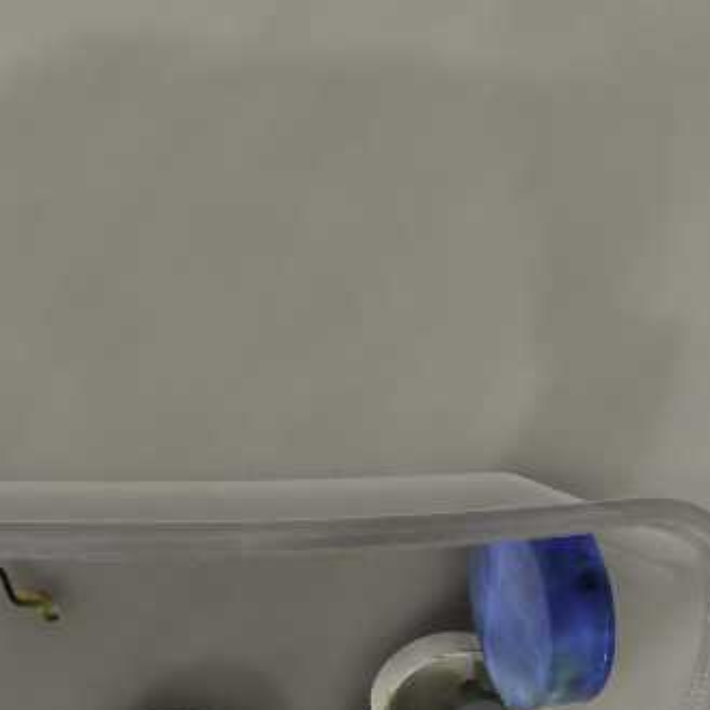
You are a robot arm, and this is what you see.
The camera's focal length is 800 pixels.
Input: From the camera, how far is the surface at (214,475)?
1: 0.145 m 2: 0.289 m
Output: 1
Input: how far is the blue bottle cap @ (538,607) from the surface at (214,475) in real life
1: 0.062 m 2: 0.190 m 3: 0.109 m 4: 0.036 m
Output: 1
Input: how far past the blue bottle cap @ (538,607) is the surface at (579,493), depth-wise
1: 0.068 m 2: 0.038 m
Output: 2
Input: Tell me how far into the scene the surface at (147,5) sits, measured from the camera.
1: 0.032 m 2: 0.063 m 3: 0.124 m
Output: 3
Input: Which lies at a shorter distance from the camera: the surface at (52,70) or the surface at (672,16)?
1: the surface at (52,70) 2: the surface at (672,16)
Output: 1
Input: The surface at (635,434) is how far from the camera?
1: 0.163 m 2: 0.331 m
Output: 1
